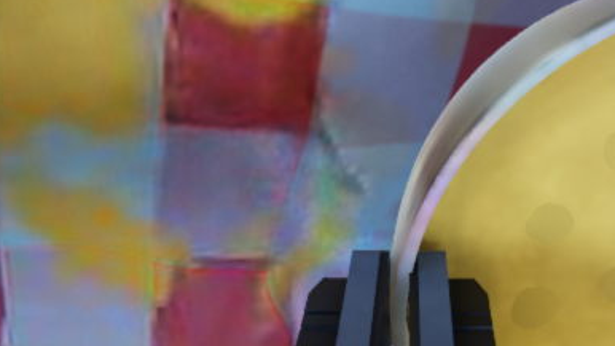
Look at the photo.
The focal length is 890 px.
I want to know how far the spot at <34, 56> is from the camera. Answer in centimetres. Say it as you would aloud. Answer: twenty-three centimetres
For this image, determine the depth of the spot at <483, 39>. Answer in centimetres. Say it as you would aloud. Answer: twenty-four centimetres
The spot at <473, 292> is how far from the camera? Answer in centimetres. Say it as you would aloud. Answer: fifteen centimetres
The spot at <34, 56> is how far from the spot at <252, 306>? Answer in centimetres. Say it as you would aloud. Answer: nine centimetres
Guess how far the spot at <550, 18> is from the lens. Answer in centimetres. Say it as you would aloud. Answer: fifteen centimetres
